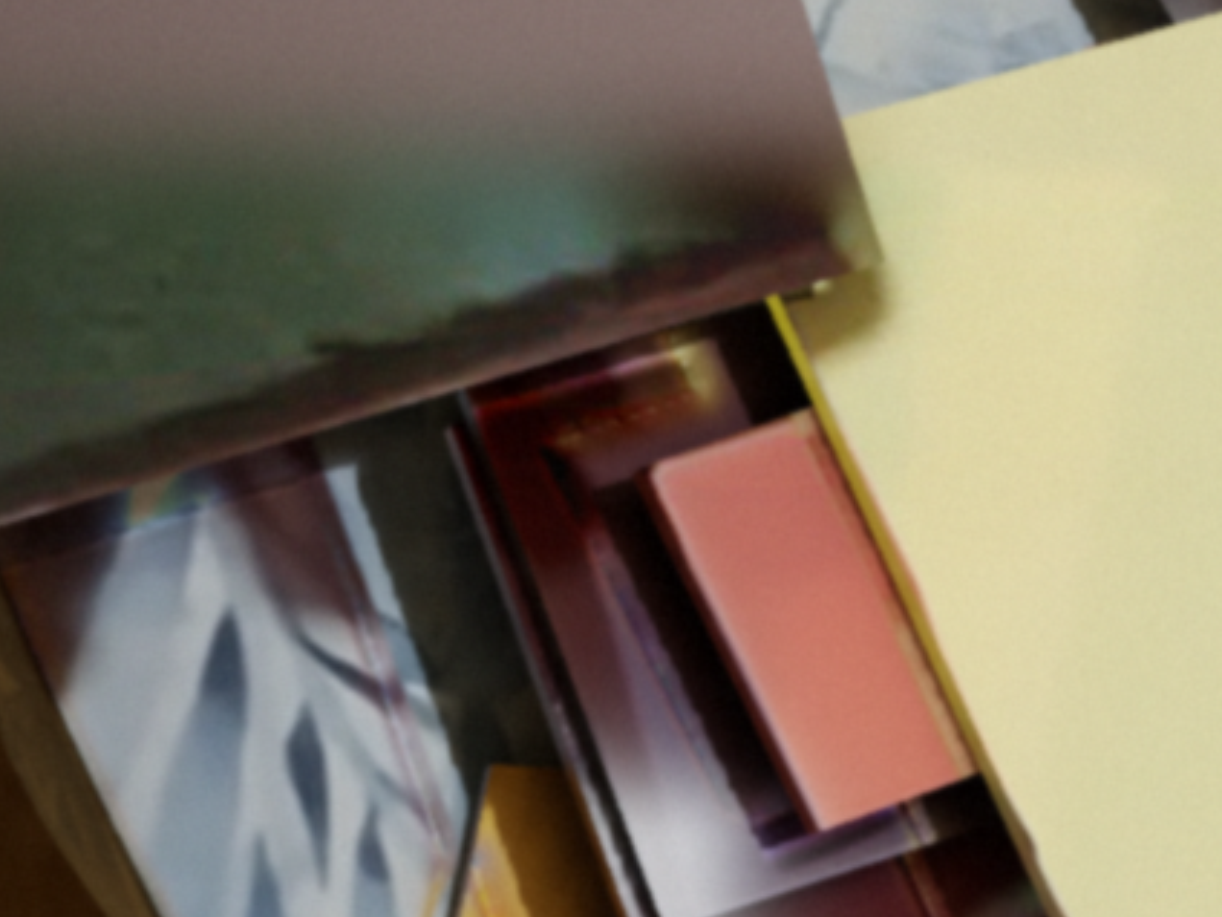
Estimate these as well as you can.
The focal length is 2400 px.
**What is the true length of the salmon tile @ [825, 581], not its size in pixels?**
Approximately 6.3 centimeters

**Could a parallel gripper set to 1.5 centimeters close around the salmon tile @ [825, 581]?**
No

